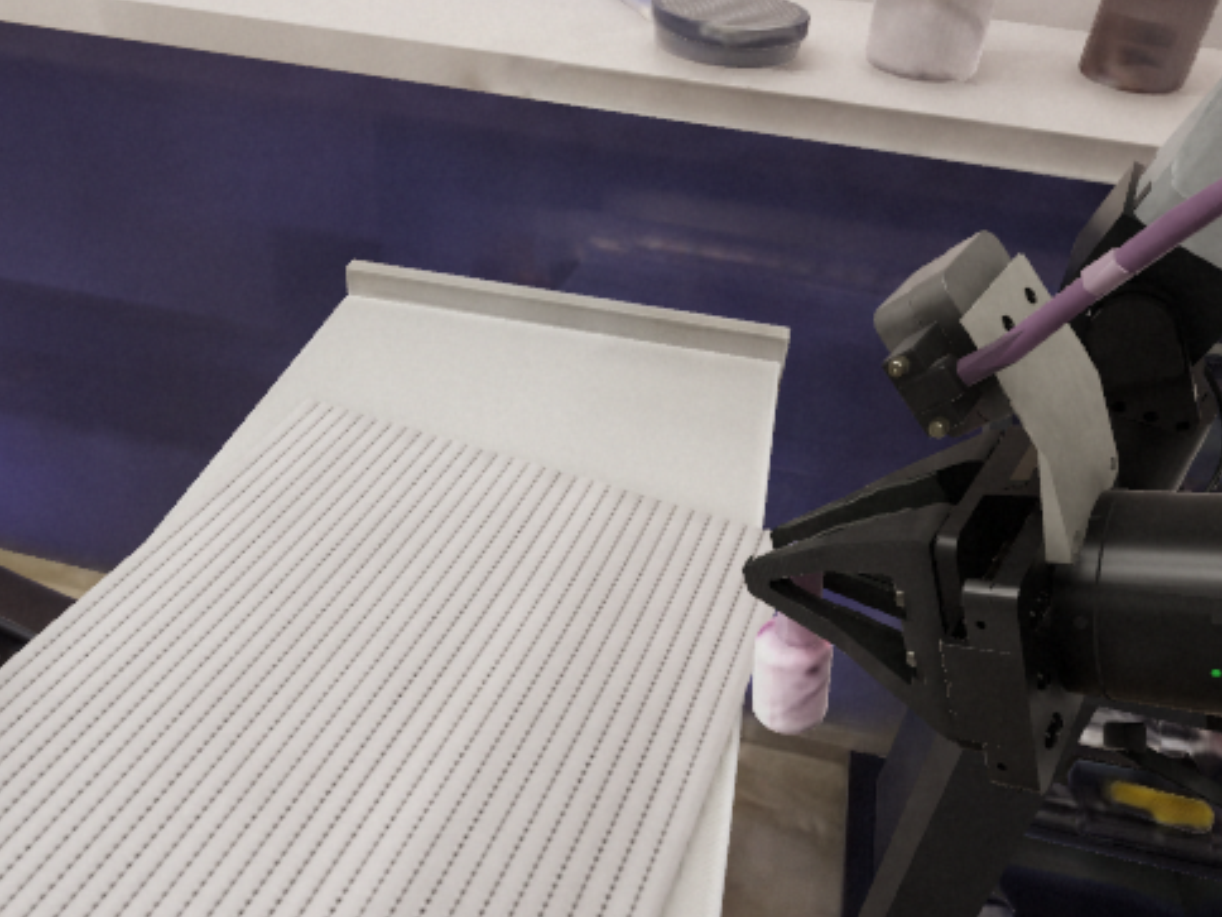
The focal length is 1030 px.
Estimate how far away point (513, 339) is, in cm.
67.3
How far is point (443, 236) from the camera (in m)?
1.048
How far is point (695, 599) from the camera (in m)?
0.492
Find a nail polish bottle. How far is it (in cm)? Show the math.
Location: (776, 675)
Edge pixels: (752, 672), (830, 680)
Span in the image = √((830 − 752)² + (680 − 672)²) = 78 px
Real span ≈ 2.7 cm
Depth = focal length × real span / span in the image = 1030 × 2.7 / 78 = 35.7 cm
